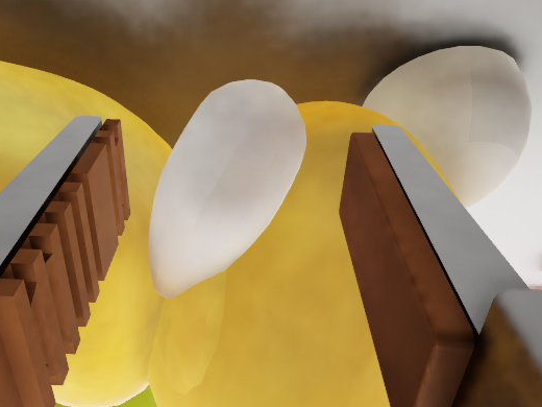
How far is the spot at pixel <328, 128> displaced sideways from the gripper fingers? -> 0.7 inches right
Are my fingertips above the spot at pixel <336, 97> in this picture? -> no
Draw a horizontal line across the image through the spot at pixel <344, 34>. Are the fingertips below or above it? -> below
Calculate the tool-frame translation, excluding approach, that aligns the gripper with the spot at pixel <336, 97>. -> 1.0 inches right, then 0.4 inches down
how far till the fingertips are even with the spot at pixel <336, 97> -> 2.5 inches
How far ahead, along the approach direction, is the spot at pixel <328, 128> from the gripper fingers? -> 1.2 inches
